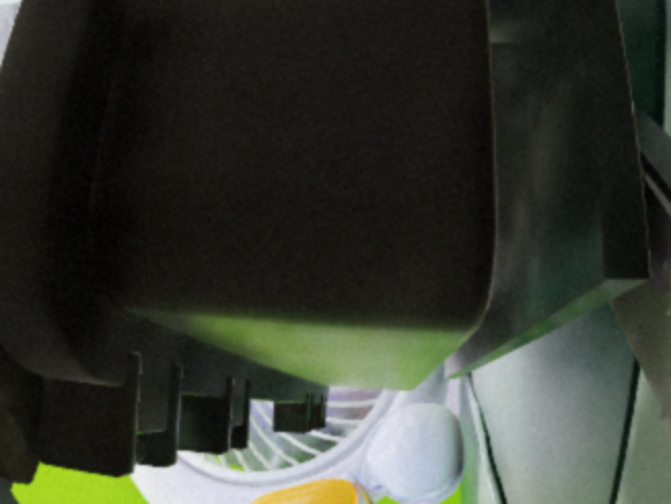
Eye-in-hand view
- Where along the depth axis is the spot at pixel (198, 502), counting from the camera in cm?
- ~37.5 cm
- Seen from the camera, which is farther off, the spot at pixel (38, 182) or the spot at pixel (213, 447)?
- the spot at pixel (213, 447)
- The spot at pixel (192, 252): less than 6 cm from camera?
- yes
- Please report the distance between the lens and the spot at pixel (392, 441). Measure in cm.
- ~35.9 cm
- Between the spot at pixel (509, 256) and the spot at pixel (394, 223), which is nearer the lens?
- the spot at pixel (394, 223)
